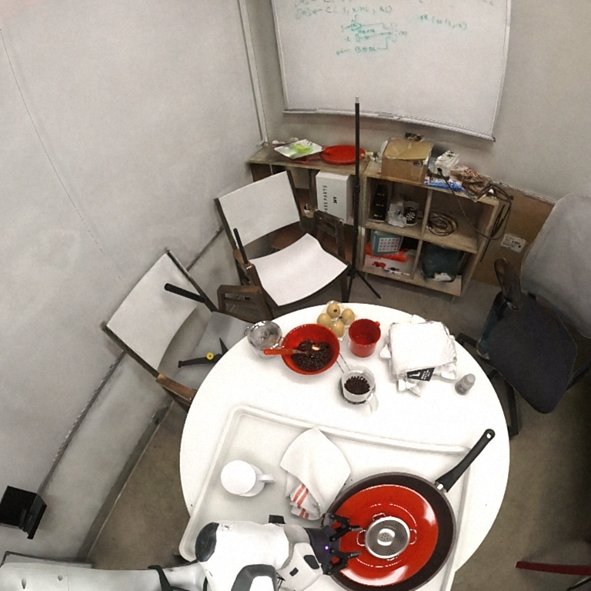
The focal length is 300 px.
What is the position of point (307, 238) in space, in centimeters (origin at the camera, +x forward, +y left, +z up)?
(167.3, -6.8, 32.7)

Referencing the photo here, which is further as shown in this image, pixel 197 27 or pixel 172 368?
pixel 172 368

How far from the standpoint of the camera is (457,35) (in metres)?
0.861

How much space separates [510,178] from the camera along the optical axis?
1.281 meters

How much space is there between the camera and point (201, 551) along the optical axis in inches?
12.02

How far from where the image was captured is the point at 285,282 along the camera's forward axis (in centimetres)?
150.6

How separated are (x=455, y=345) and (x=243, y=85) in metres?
1.626

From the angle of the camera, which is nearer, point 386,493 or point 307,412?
point 386,493

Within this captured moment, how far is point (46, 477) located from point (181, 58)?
182.3cm

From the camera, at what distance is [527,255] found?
1052 mm

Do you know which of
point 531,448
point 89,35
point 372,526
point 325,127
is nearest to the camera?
point 372,526

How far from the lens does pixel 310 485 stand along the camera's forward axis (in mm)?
564

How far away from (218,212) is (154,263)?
44.9cm

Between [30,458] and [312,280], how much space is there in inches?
59.68

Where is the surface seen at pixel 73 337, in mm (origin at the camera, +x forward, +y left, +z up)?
(868, 810, -153)

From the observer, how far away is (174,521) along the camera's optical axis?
108.8cm

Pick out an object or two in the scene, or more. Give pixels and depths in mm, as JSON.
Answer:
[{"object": "office chair", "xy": [536, 328], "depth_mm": 1021}, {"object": "folded towels", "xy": [412, 342], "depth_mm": 769}, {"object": "white folded napkins", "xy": [410, 383], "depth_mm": 736}, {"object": "white towel", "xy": [305, 459], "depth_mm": 621}, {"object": "guest chair", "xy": [306, 262], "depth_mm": 1585}]

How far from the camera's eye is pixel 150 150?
98.5 cm
